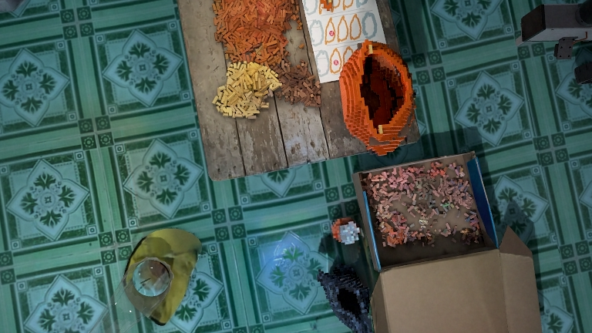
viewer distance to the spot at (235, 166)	1.55 m
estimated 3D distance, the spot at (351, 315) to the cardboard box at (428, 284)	0.24 m
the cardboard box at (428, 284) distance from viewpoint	1.76 m
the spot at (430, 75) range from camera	1.92 m
